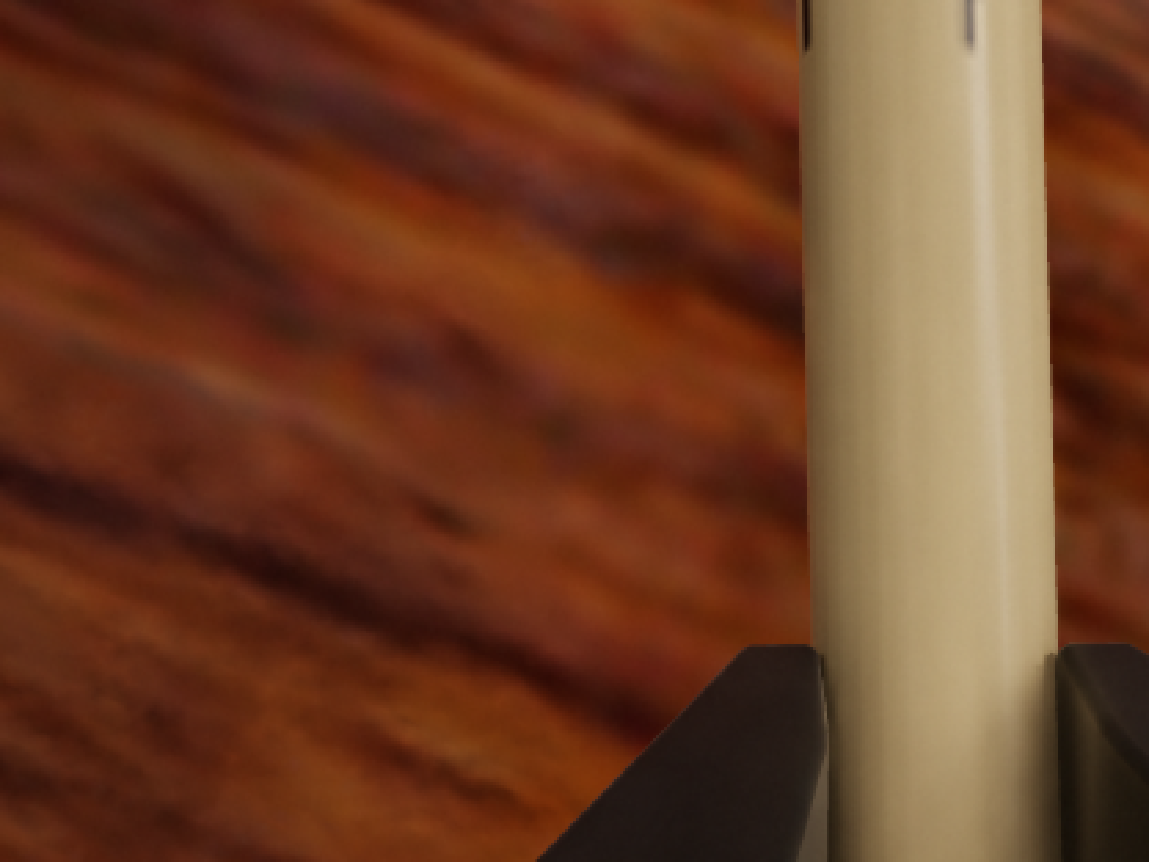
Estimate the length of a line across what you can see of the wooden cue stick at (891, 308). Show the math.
True size ≈ 1.4 cm
Opposite edges: (805, 311), (1049, 305)
Size in pixels = √((1049 − 805)² + (311 − 305)²) = 244 px
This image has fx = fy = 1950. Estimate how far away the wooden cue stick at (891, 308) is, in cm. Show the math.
Depth = focal length × true size ÷ size in pixels = 1950 × 1.4 ÷ 244 = 11.2 cm
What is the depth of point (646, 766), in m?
0.087
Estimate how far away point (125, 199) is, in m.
0.190
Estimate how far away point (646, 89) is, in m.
0.205
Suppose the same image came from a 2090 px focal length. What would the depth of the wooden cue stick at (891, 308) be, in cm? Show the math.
Depth = focal length × true size ÷ size in pixels = 2090 × 1.4 ÷ 244 = 12.0 cm
